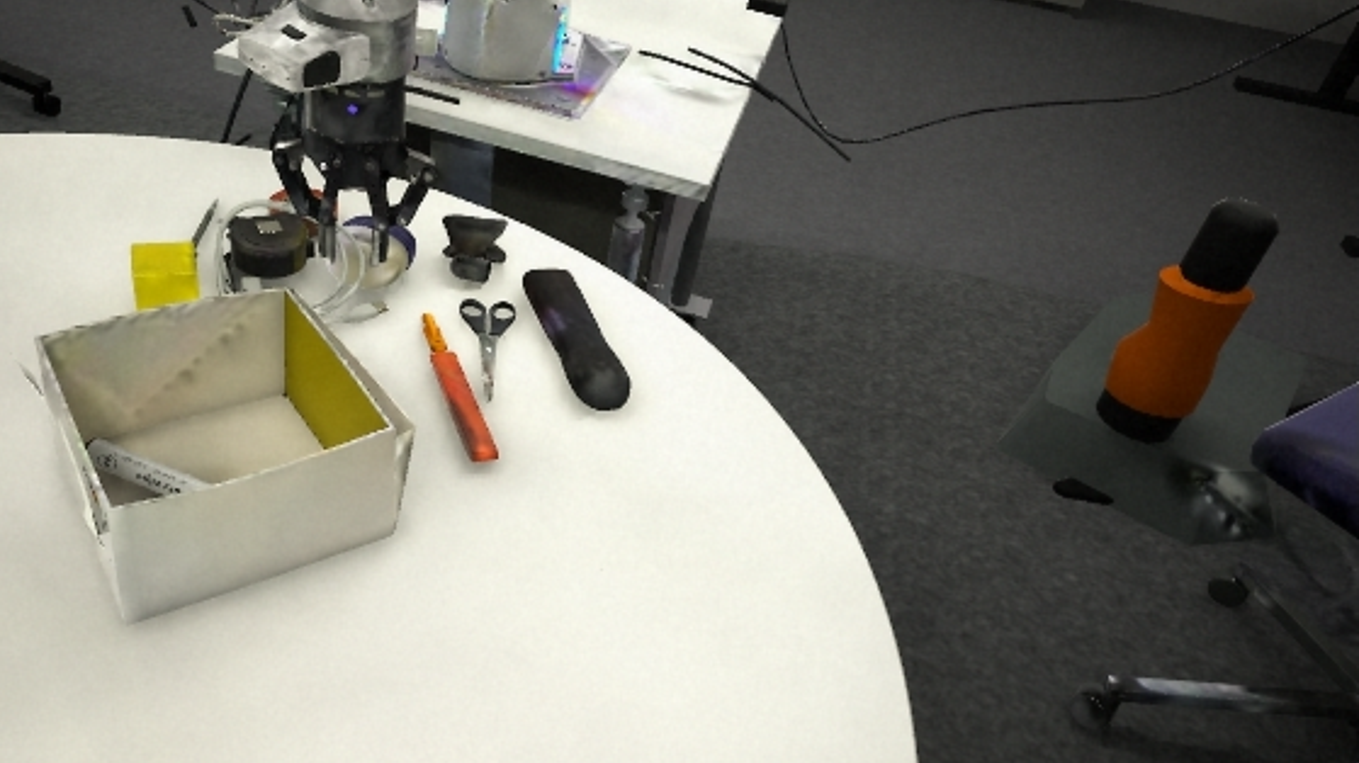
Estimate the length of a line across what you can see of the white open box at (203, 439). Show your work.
Physical size ≈ 20.4 cm
Edge pixels: (70, 486), (376, 379)
Apparent size = √((376 - 70)² + (486 - 379)²) = 324 px
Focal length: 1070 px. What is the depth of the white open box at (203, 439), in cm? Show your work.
Depth = focal length × physical size / apparent size = 1070 × 20.4 / 324 = 67.4 cm
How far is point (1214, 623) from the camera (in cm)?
181.0
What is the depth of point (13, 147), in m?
1.083
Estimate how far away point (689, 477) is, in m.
0.839
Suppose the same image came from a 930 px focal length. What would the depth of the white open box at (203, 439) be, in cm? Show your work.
Depth = focal length × physical size / apparent size = 930 × 20.4 / 324 = 58.6 cm
